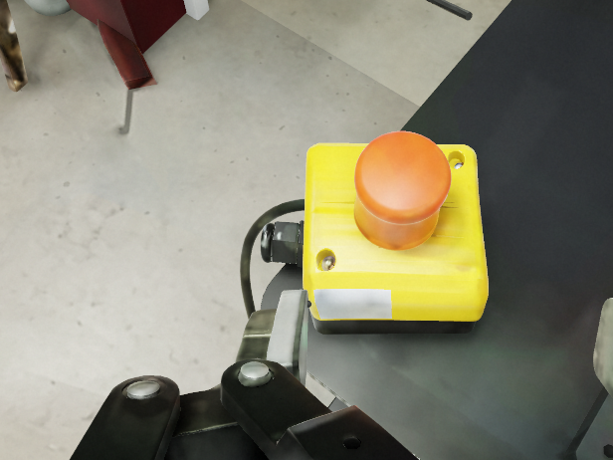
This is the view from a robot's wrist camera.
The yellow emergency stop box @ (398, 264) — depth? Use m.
0.259 m.
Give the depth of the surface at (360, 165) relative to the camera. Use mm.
235 mm.
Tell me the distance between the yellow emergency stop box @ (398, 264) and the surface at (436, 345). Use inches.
2.7 in.
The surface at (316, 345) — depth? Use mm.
306 mm.
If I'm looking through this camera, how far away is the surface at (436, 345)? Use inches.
12.0 in.
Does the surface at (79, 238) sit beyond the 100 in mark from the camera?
No.
